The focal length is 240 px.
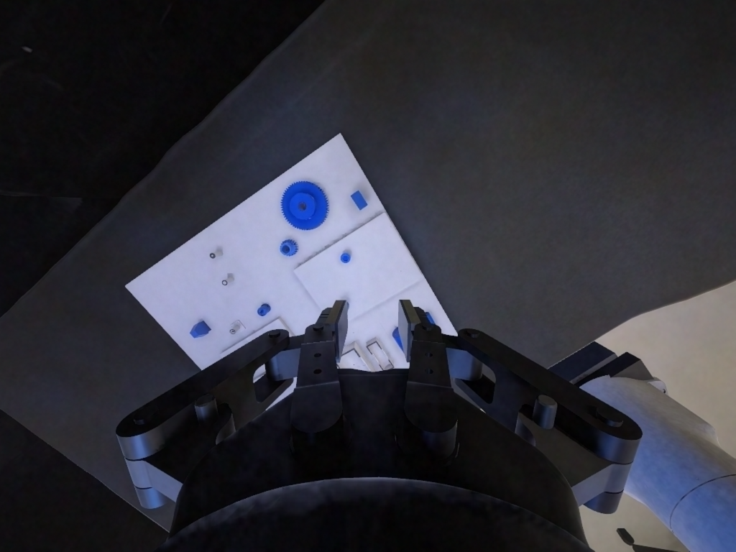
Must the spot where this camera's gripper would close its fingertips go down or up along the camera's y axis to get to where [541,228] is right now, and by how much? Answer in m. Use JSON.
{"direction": "up", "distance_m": 0.092}

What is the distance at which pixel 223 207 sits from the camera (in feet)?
1.109

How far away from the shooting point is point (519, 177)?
0.326 metres

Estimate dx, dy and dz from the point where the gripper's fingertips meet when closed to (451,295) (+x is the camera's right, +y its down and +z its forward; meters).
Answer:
(0.124, 0.003, 0.216)

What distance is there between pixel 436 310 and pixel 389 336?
0.274 ft

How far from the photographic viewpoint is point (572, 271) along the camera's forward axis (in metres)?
0.359

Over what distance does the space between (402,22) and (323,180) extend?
0.655 feet

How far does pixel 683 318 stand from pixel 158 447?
6.362 feet

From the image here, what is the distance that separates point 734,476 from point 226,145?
0.683m

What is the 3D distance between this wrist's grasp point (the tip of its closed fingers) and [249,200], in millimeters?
272

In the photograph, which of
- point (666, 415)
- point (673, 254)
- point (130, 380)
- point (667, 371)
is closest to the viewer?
point (666, 415)

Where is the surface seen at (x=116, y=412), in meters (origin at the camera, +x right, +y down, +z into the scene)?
(-0.443, 0.241, 0.429)

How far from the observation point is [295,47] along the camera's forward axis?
29.0 centimetres

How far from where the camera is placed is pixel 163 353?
398 millimetres

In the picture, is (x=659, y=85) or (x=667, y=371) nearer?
(x=659, y=85)

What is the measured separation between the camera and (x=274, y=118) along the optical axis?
30.9cm

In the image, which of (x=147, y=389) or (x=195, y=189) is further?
(x=147, y=389)

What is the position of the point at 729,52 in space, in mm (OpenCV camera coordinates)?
(429, -265, 290)

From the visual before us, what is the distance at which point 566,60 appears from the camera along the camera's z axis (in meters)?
0.292

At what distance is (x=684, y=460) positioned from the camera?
27.9 cm

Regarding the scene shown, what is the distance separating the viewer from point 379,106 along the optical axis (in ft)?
1.002

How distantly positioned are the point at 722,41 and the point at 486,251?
352 millimetres

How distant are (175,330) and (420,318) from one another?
1.358 ft

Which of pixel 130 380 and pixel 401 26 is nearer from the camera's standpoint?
pixel 401 26

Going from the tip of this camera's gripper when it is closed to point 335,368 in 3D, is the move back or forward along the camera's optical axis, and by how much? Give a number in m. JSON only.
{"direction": "back", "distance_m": 0.076}

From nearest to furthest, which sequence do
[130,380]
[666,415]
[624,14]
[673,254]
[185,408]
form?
[185,408]
[624,14]
[666,415]
[673,254]
[130,380]

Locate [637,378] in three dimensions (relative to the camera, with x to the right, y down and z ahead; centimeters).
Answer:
(42.2, 16.0, 38.2)
